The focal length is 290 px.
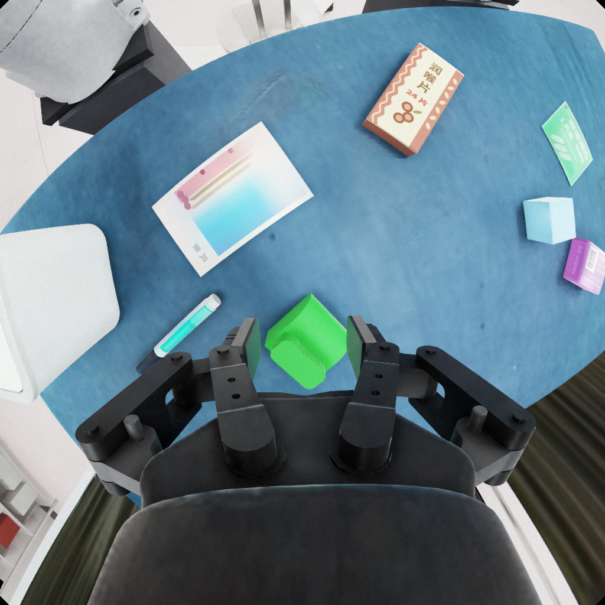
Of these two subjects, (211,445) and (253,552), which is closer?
(253,552)

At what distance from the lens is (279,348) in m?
0.259

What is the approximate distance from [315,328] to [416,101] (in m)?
0.246

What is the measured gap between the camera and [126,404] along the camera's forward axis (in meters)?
0.076

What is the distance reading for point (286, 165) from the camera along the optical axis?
0.259 metres

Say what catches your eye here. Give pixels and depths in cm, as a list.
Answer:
- postcard (254, 171): 26.1 cm
- green flat packet (568, 152): 23.9 cm
- green block (300, 351): 26.0 cm
- teal marker (197, 318): 29.1 cm
- purple box (589, 260): 25.2 cm
- light blue cube (540, 218): 24.5 cm

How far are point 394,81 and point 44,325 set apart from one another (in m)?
0.381

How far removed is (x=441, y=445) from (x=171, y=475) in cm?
6.6

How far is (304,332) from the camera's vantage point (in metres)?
0.274

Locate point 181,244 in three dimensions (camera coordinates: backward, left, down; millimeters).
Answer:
(-281, 127, -60)

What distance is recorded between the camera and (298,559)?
1.9 centimetres

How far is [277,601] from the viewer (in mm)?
14

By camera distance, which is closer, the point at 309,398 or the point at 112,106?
the point at 309,398

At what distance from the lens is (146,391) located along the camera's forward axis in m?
0.084

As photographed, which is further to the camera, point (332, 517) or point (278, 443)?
point (278, 443)

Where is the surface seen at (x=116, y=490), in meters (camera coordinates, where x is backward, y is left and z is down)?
(-0.064, 0.058, 0.058)

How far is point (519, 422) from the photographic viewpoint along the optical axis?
61mm

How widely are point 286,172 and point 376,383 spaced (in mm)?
238
